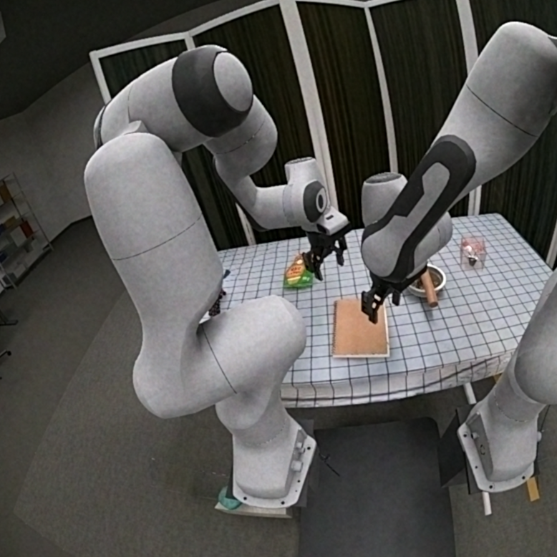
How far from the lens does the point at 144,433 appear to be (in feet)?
4.575

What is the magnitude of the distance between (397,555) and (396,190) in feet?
3.693

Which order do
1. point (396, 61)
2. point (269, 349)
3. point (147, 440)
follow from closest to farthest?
point (269, 349) < point (396, 61) < point (147, 440)

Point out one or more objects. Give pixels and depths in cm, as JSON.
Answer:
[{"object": "transparent pinkish square", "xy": [471, 254], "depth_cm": 82.8}]

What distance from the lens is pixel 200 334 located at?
35.7cm

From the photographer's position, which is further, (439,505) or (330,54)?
(330,54)

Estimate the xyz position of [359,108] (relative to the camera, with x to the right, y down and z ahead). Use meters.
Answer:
(0.403, -0.845, 1.269)

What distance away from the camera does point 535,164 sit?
833mm

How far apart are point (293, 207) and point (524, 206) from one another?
1.147m

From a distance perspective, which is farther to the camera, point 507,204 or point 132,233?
point 507,204

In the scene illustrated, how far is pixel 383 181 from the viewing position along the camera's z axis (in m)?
0.463

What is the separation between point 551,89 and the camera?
16.0cm

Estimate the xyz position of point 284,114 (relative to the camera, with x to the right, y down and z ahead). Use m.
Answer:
(0.029, -0.741, 1.195)

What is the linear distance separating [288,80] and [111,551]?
2.353m

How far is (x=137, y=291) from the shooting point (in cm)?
27.2

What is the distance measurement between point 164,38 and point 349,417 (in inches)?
77.94

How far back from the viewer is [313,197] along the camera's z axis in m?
0.594

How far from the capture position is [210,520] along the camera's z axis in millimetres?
975
